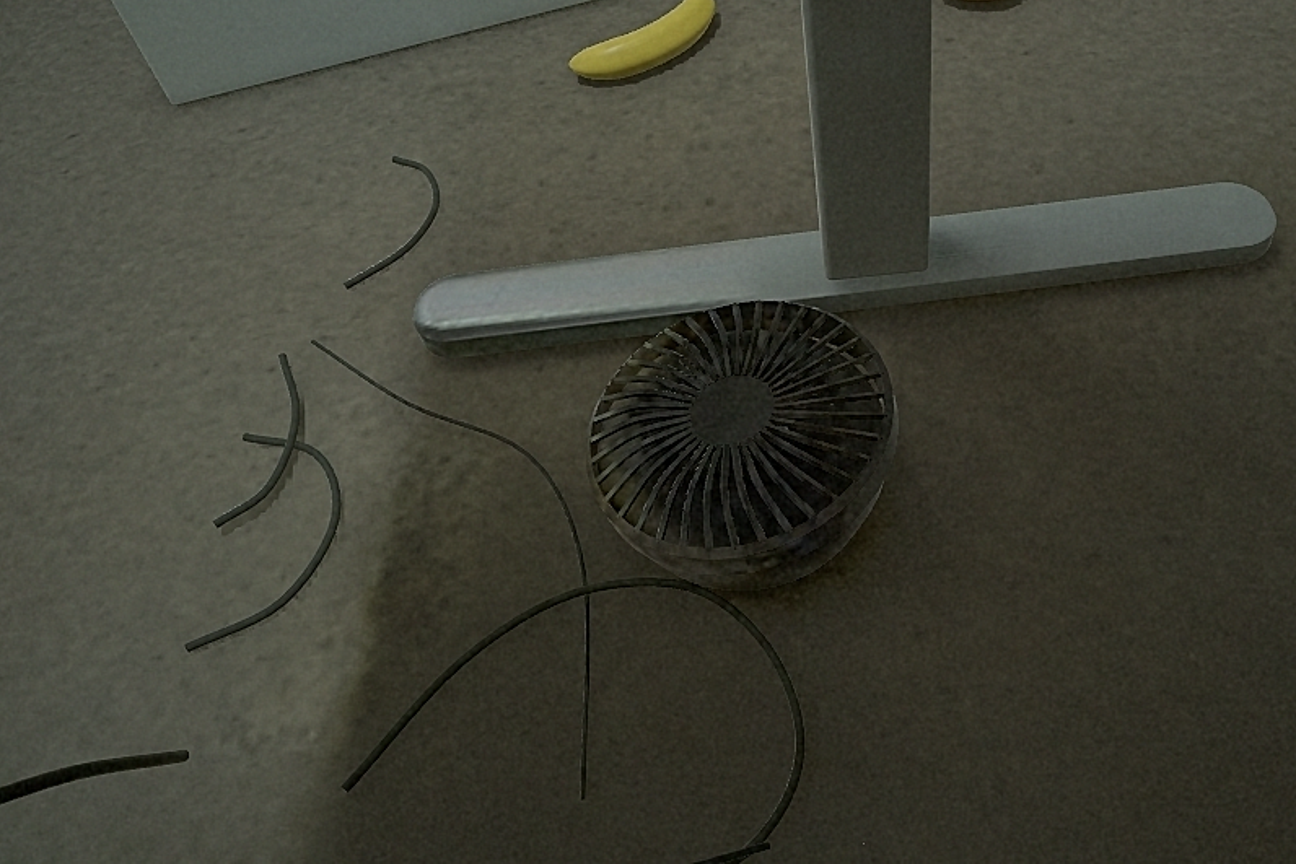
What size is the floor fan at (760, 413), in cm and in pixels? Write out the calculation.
Actual size ≈ 20.7 cm
Edge pixels: (662, 567), (826, 311)
Size in pixels = √((826 - 662)² + (567 - 311)²) = 304 px
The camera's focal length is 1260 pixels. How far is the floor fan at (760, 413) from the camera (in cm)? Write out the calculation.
Distance = focal length · actual size / size in pixels = 1260 · 20.7 / 304 = 85.8 cm
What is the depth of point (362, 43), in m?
1.21
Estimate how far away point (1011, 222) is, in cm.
98.2
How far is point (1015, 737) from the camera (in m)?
0.76
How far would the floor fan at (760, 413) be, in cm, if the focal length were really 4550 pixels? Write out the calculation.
Distance = focal length · actual size / size in pixels = 4550 · 20.7 / 304 = 309.8 cm
